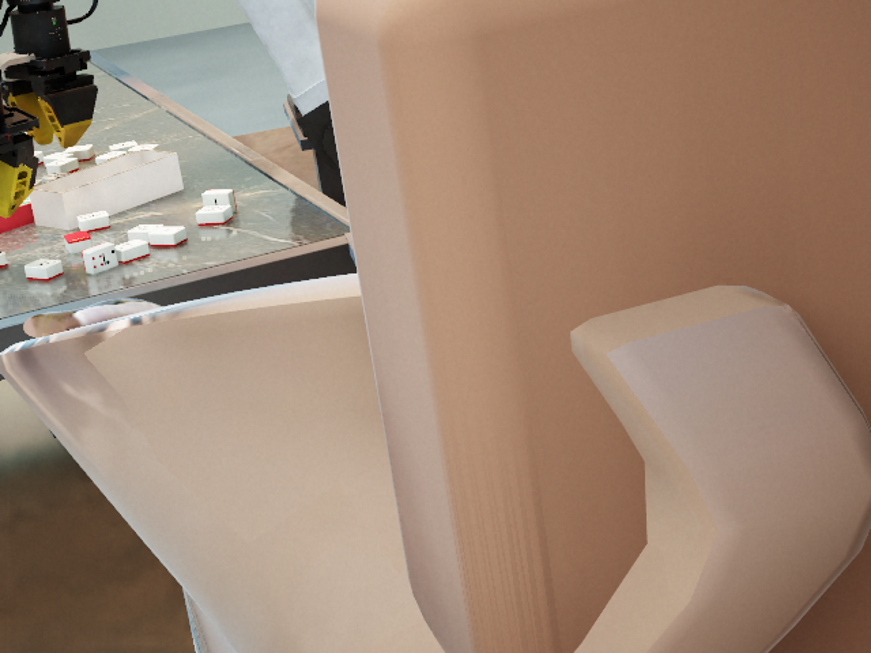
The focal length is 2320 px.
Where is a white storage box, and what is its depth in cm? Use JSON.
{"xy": [132, 188], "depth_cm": 230.6}
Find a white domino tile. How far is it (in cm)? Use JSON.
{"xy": [162, 238], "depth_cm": 214.2}
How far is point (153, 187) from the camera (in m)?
2.32
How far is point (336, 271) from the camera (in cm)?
206.3
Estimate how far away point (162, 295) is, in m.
2.01
